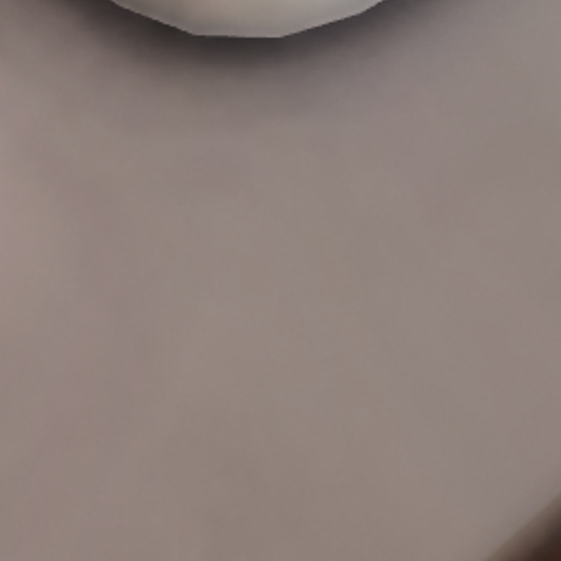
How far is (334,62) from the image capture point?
0.642 meters

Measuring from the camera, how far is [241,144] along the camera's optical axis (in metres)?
0.639

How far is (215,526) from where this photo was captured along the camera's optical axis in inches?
24.70

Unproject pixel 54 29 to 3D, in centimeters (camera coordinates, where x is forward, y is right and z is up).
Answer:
(64.3, -4.2, 4.7)

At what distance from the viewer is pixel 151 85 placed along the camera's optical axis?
2.104 feet

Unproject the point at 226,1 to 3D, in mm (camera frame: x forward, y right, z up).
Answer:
(614, -10, 50)

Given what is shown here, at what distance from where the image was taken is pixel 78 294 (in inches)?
24.99

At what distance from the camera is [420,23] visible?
64.3 cm

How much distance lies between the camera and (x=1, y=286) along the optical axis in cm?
63.5

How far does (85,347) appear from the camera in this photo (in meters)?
0.633

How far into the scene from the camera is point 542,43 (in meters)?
0.642

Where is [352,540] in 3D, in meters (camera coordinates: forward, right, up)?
(0.627, 0.013, -0.047)
